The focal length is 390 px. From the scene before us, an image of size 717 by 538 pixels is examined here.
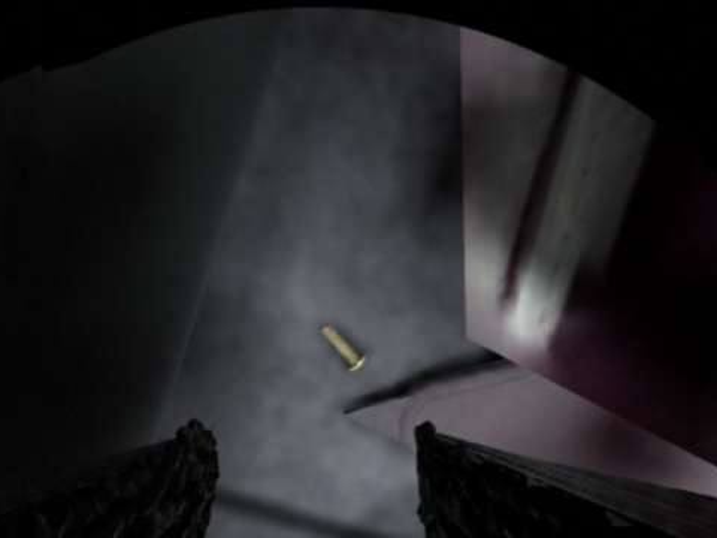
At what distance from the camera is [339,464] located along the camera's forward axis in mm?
220

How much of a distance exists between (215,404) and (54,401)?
4.68 inches

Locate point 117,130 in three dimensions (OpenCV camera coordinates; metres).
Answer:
(-0.058, -0.033, 0.088)

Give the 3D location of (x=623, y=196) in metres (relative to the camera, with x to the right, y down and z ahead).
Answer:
(0.082, -0.023, 0.132)

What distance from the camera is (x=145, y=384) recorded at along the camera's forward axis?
5.44 inches

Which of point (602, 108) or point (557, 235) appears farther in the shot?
point (557, 235)

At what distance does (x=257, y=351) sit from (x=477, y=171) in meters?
0.148

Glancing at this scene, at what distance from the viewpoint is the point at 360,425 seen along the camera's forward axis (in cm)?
22.0

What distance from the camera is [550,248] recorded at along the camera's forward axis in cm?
16.3

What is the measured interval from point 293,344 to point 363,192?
0.091 m

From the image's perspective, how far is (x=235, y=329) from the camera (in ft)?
0.673

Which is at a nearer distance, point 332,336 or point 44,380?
point 44,380

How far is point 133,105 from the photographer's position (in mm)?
90

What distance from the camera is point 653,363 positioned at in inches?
5.00

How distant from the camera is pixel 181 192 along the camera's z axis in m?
0.120

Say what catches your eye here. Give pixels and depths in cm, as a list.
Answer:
- screw [327,332]: 20.7 cm

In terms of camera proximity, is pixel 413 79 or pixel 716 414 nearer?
pixel 716 414

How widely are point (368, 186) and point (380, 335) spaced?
0.082 metres
